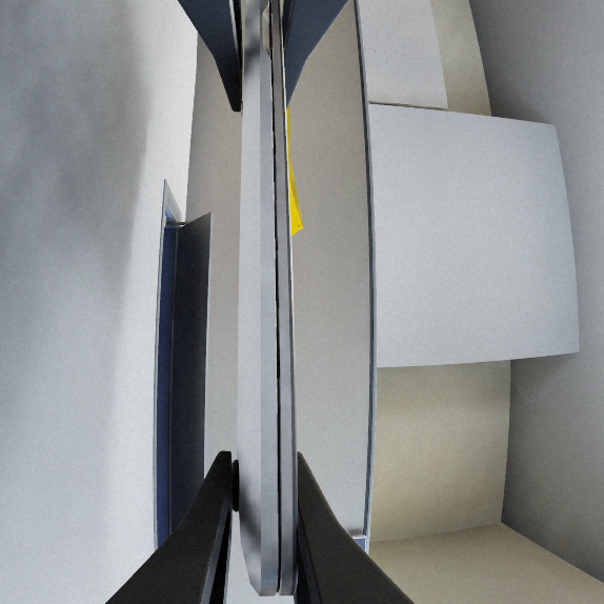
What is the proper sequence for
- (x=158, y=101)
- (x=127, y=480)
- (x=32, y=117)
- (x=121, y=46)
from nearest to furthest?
(x=32, y=117), (x=121, y=46), (x=127, y=480), (x=158, y=101)

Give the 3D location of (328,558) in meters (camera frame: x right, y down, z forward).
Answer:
(0.006, 0.049, 0.084)

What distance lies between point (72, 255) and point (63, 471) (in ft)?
0.326

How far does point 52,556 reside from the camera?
0.555 ft

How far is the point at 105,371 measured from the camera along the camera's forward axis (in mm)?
264

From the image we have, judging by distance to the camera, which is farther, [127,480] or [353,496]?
[353,496]

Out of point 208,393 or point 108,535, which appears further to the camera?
point 208,393

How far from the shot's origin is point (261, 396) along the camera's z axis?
0.103 m

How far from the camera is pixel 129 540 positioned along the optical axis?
31.6 centimetres

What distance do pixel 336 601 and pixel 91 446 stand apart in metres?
0.201

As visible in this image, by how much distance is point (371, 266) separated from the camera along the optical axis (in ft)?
2.249

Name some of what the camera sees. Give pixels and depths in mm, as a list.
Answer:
- closed silver laptop (275, 499): 96 mm

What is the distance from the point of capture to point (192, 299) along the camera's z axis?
0.512m

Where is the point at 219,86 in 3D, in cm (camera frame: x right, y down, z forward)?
(-12.5, -32.8, 68.0)

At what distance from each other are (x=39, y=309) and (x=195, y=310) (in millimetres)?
337

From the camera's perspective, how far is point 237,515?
2.091 ft

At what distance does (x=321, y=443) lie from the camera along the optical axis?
0.659m

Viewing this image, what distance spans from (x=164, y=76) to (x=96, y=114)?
0.215 m
